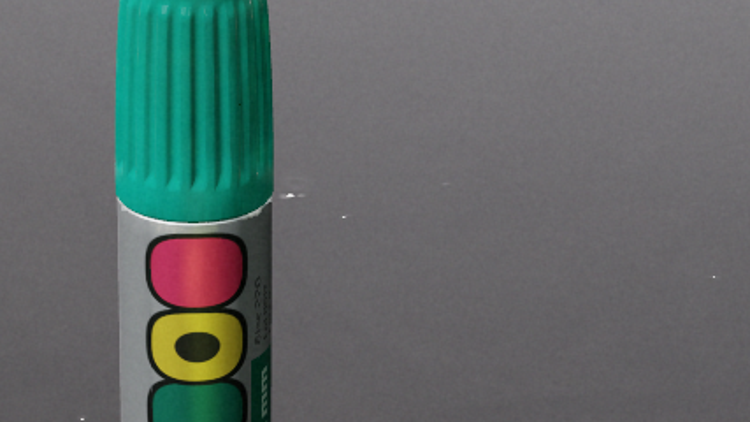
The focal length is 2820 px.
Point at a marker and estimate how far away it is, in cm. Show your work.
Location: (202, 361)
Endpoints: (119, 321), (272, 321)
Apparent size = 272 - 119 = 153 px
Real size ≈ 1.7 cm
Distance = focal length * real size / apparent size = 2820 * 1.7 / 153 = 31.3 cm
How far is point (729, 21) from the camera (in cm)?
62.1
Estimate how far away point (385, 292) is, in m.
0.487
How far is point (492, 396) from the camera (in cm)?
45.2
